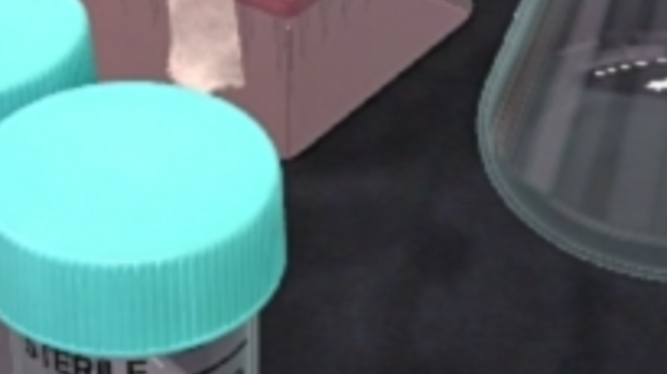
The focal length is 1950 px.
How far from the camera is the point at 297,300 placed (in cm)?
38.3

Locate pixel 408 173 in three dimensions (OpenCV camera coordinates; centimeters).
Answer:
(1.6, -0.3, 41.9)

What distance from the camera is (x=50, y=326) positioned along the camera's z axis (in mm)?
203

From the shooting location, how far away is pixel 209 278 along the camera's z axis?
0.201 meters

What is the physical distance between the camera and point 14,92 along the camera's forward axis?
222 millimetres

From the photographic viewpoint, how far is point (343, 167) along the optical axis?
420mm

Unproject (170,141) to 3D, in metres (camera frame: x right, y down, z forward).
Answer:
(-0.018, -0.005, 0.214)

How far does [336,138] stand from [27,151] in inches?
8.67

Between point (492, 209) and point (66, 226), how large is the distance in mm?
216

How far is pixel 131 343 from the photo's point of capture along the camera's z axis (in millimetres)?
202

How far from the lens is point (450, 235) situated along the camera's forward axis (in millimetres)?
401

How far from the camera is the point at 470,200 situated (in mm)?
411

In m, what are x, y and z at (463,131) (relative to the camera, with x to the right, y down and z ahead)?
(0.029, -0.012, 0.432)

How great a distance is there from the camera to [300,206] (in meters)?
0.408
